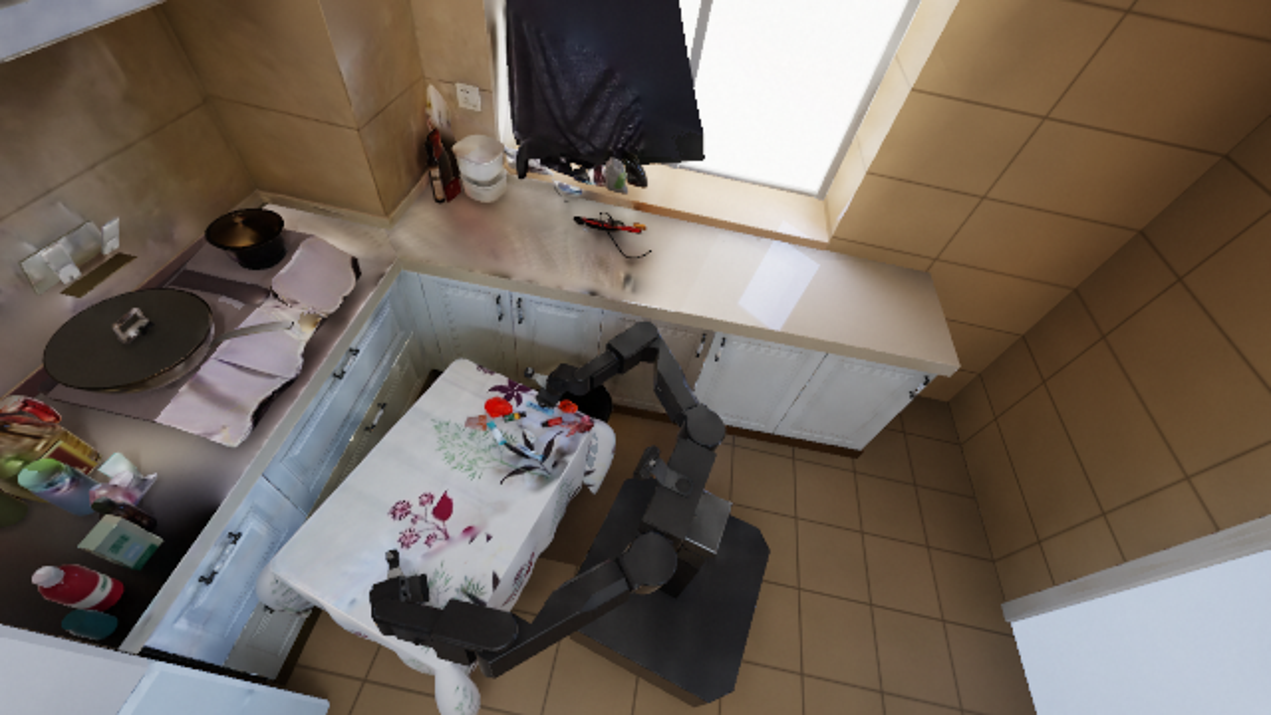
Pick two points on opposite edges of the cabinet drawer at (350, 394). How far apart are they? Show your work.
Real size ≈ 80.6 cm
Endpoints: (283, 495), (407, 310)
Apparent size = √((407 - 283)² + (495 - 310)²) = 223 px
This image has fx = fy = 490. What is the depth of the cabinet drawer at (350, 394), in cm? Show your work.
Distance from the camera = focal length × real size / apparent size = 490 × 80.6 / 223 = 177.1 cm
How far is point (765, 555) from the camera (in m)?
1.827
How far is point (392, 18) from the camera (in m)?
1.615
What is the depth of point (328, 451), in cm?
162.8
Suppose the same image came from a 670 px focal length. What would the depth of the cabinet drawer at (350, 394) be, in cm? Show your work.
Distance from the camera = focal length × real size / apparent size = 670 × 80.6 / 223 = 242.2 cm
